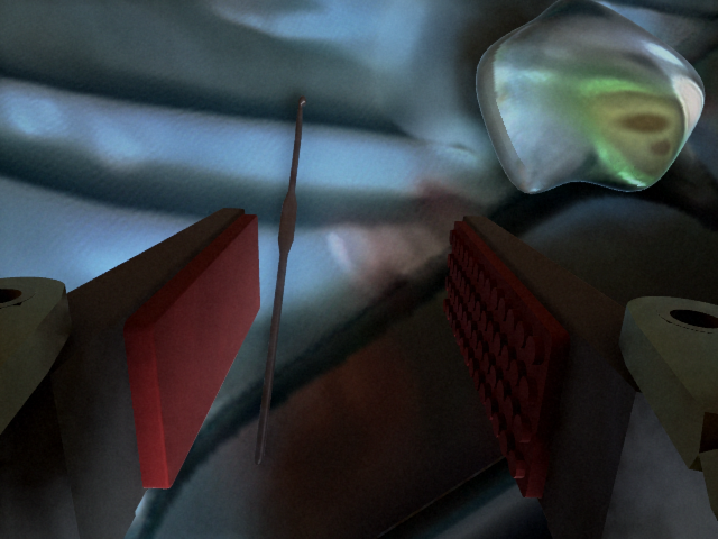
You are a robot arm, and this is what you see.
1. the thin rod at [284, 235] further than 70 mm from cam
yes
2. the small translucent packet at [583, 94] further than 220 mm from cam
no
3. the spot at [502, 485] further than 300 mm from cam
no
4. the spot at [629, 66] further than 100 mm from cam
yes
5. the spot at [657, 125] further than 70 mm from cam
yes
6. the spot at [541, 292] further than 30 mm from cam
yes
